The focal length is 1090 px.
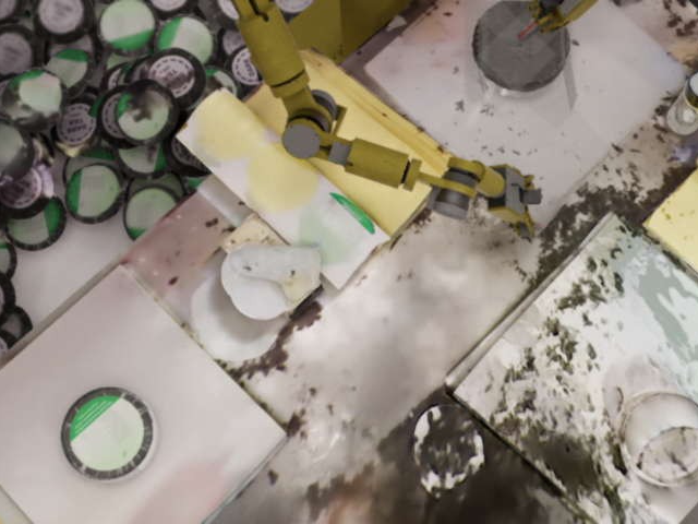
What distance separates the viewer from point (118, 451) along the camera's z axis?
215.9cm

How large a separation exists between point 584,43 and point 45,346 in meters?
1.347

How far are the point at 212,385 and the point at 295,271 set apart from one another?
0.292 metres

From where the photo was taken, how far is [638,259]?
7.559 feet

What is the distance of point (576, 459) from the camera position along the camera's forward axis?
7.212 ft

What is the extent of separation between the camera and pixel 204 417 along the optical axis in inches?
87.74

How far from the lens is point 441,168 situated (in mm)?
2332

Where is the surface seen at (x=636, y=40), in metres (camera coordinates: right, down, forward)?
(0.640, -0.492, 2.441)

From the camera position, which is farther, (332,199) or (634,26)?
(634,26)

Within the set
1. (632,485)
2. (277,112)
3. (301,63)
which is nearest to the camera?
(301,63)

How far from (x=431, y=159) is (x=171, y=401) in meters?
0.746

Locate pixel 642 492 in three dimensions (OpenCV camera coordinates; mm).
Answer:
(584, 458, 2179)

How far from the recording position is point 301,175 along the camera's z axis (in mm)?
2301

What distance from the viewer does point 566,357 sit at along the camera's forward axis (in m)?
2.252

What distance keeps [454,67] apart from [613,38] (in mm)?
361

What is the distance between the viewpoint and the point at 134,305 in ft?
7.521

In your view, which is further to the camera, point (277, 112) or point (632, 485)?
point (277, 112)
